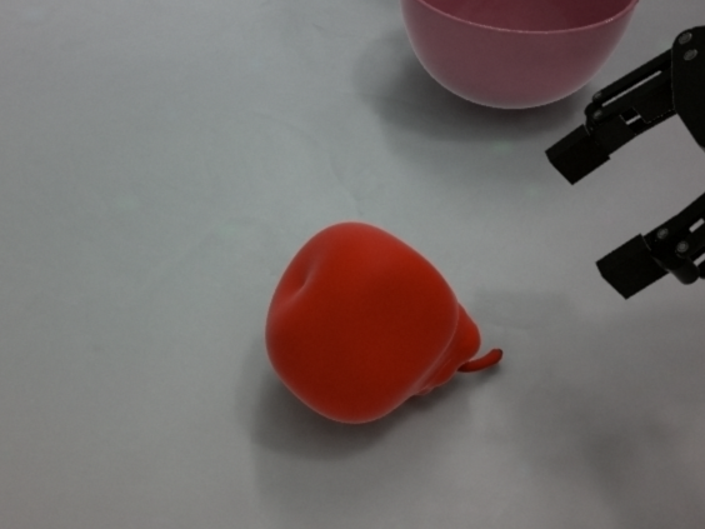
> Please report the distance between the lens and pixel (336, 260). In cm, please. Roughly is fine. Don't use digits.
thirty-six centimetres
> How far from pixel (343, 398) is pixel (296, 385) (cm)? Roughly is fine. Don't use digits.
two centimetres
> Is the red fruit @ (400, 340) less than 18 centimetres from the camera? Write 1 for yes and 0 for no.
0
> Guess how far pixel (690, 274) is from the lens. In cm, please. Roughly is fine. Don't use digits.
thirty-two centimetres
